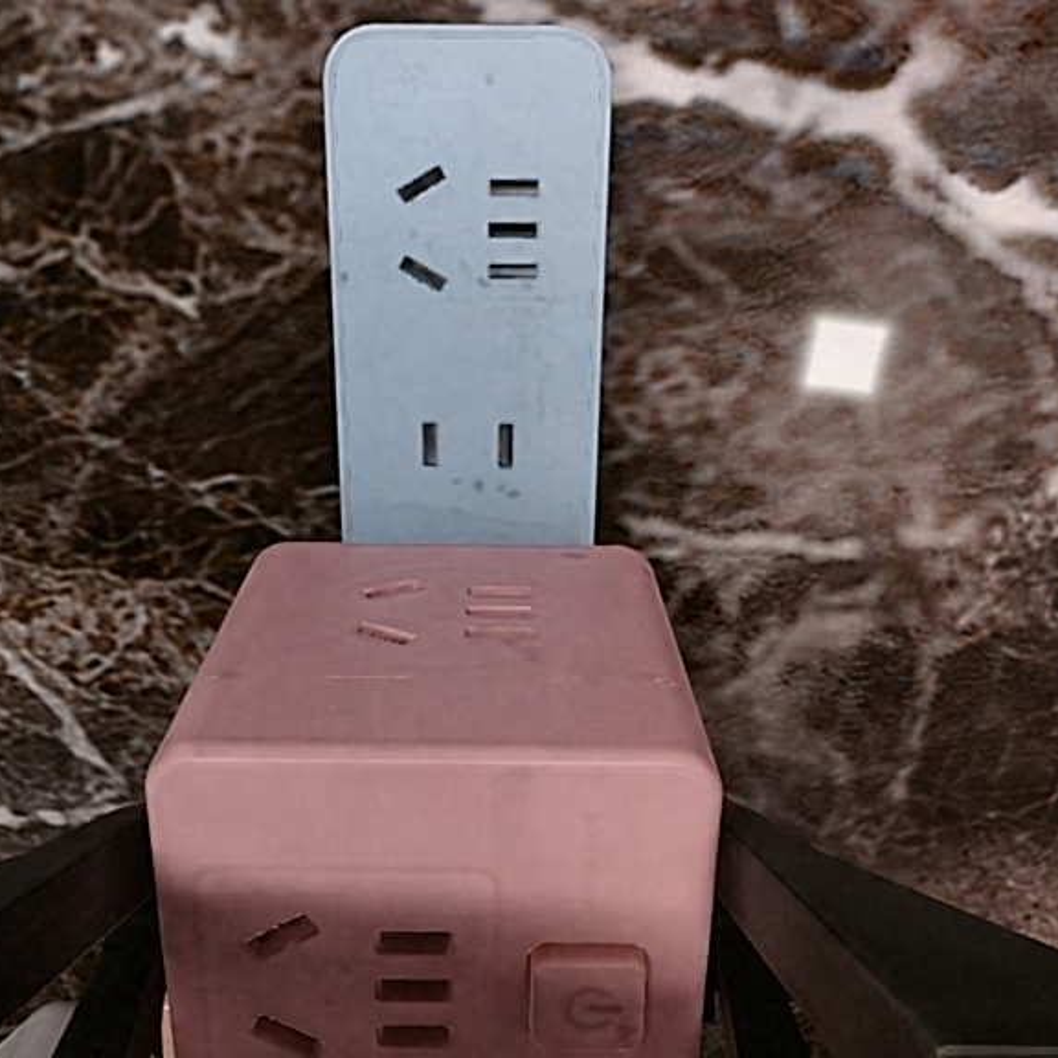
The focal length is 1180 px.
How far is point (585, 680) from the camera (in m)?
0.13
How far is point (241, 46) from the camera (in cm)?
20.1
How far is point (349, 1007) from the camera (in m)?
0.13
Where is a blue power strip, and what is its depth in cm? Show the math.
Pixel: (489, 291)
Edge pixels: (332, 283), (603, 285)
Size in pixels = √((603 - 332)² + (285 - 283)²) = 271 px
Physical size ≈ 4.3 cm
Distance = focal length × physical size / size in pixels = 1180 × 4.3 / 271 = 18.7 cm
